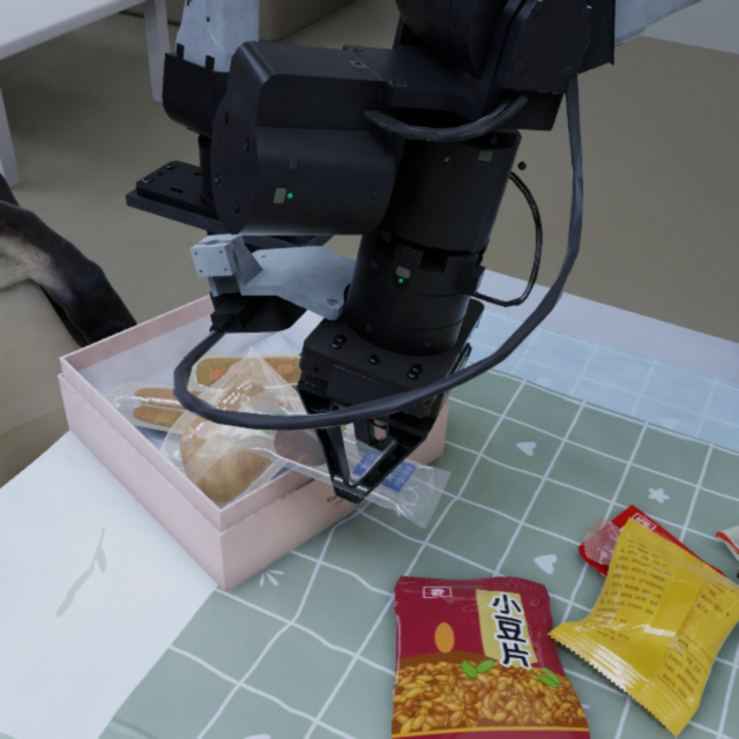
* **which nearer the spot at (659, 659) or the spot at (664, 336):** the spot at (659, 659)
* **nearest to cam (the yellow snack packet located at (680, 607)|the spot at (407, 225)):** the spot at (407, 225)
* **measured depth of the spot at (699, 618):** 53.0 cm
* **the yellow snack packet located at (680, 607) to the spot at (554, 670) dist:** 7.9 cm
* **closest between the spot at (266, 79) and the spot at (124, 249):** the spot at (266, 79)
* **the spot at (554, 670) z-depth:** 53.1 cm
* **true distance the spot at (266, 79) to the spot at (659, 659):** 37.8 cm
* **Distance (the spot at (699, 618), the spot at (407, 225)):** 29.4 cm
